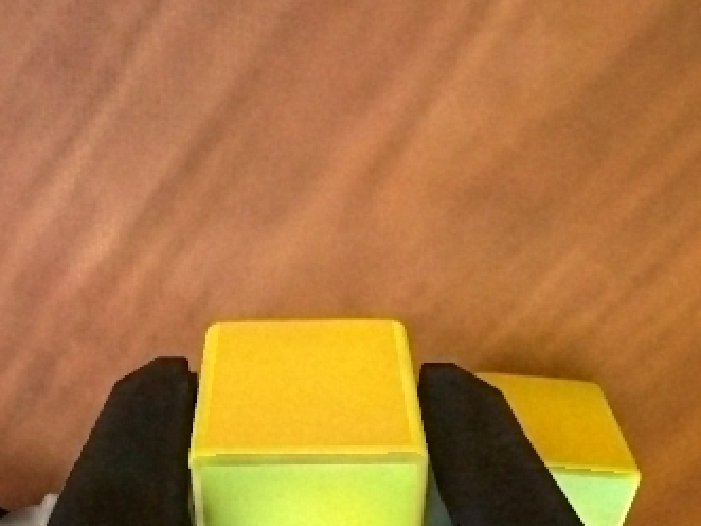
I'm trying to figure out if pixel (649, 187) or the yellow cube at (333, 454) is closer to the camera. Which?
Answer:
the yellow cube at (333, 454)
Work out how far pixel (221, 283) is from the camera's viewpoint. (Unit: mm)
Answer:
177 mm
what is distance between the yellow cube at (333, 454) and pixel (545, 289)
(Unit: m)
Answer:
0.089 m
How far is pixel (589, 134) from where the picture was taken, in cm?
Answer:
16.4 cm
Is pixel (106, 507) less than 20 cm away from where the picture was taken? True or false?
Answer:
true
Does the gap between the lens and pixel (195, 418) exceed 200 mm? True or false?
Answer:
false
